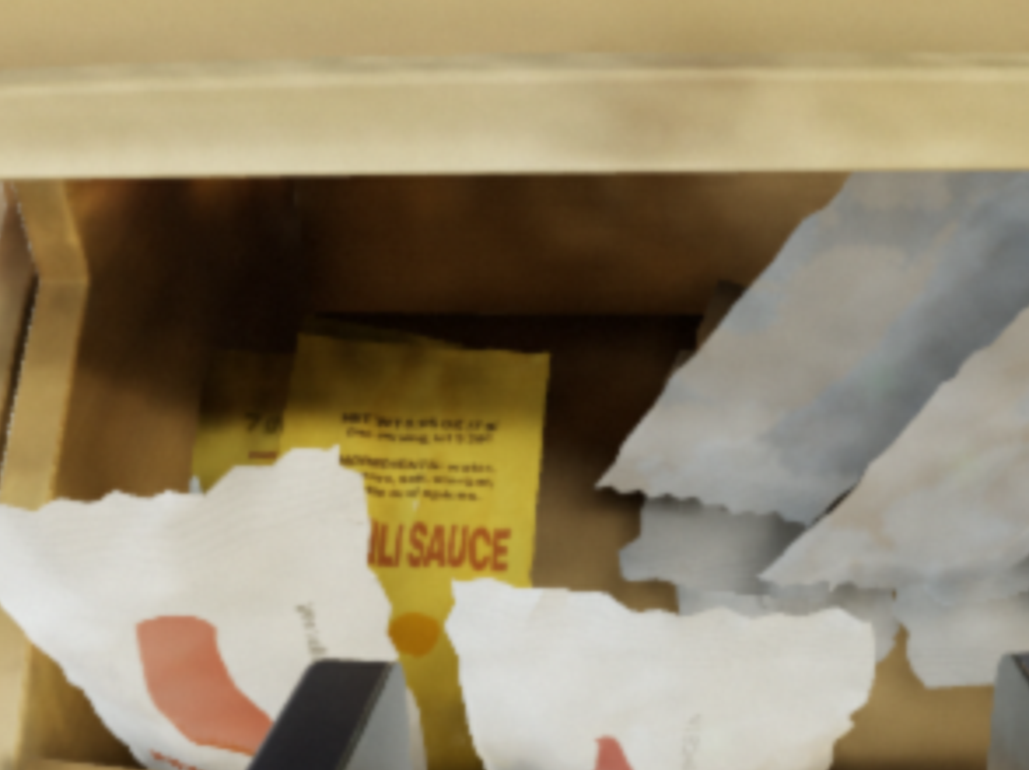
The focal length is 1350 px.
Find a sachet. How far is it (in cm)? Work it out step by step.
Pixel: (596, 719)
Edge pixels: (462, 683), (849, 717)
Span in the image = √((849 − 462)² + (717 − 683)²) = 388 px
Actual span ≈ 3.7 cm
Depth = focal length × actual span ÷ span in the image = 1350 × 3.7 ÷ 388 = 12.9 cm
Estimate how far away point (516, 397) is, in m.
0.20
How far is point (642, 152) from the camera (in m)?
0.09
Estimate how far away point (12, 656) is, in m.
0.14
